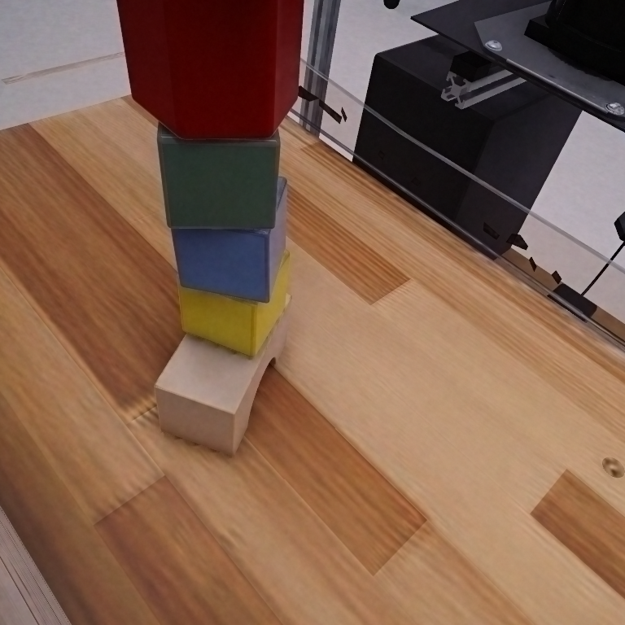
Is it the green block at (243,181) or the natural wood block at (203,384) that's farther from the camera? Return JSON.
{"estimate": "natural wood block"}
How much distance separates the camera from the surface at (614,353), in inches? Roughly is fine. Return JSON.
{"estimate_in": 11}
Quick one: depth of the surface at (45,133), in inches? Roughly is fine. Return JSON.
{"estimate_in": 13}
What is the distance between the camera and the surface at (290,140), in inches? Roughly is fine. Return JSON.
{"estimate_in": 14}
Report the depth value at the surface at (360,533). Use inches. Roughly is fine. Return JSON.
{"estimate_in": 8}
